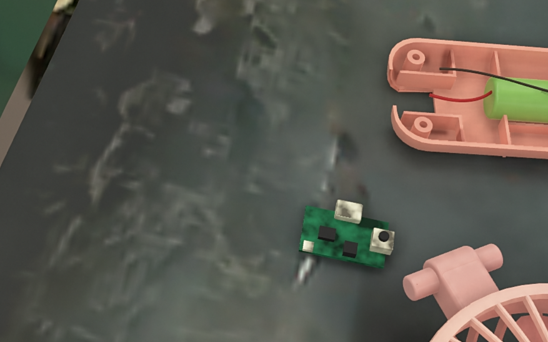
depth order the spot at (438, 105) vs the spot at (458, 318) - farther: the spot at (438, 105)
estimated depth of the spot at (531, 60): 17.1 inches
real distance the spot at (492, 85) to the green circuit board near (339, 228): 2.9 inches
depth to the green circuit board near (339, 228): 15.4 inches
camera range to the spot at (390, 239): 15.2 inches
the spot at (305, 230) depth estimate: 15.3 inches
